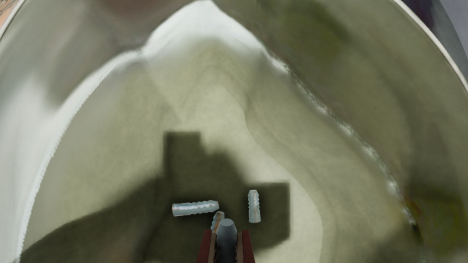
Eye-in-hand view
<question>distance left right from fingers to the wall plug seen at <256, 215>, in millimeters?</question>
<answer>Probably 20mm to the right.</answer>
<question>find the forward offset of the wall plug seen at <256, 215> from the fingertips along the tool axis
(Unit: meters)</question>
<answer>0.041m from the fingertips.</answer>
